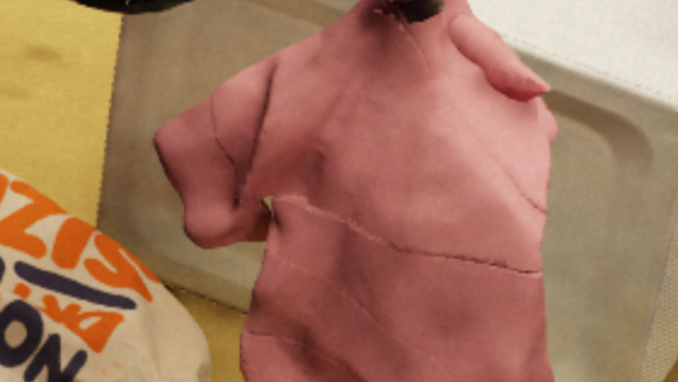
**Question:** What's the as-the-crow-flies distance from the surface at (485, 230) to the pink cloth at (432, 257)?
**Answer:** Around 0.03 m, point to point.

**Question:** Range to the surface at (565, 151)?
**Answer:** About 2.36 m from the camera.

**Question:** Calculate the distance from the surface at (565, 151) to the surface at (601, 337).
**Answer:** 0.13 m or so.

